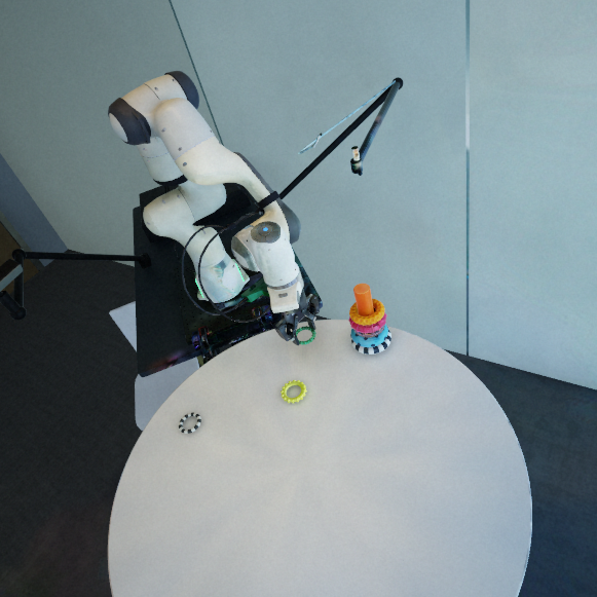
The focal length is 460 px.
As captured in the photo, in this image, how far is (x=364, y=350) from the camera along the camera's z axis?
3.920 ft

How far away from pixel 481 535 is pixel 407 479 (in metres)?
0.165

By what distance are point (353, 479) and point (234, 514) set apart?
10.47 inches

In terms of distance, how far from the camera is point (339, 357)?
1.226 meters

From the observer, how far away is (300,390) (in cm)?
117.3

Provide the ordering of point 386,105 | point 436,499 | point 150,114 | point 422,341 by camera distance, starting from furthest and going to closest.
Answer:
point 386,105, point 422,341, point 150,114, point 436,499

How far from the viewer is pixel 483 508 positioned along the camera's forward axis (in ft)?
2.841

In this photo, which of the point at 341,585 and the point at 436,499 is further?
the point at 436,499

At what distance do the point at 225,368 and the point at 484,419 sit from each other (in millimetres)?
683

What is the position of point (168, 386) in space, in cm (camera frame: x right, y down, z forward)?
(-61.7, 41.8, 215.2)

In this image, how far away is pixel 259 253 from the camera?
101.7 cm

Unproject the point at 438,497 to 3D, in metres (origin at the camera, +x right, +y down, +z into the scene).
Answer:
(0.274, 0.392, 0.899)

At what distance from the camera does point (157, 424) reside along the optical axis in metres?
1.203

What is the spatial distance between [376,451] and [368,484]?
7.7 centimetres

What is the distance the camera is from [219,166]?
1030 mm

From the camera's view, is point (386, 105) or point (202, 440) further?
point (386, 105)

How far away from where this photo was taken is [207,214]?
136.7 centimetres

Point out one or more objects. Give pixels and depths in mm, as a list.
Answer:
- orange stake [366,301]: 1117 mm
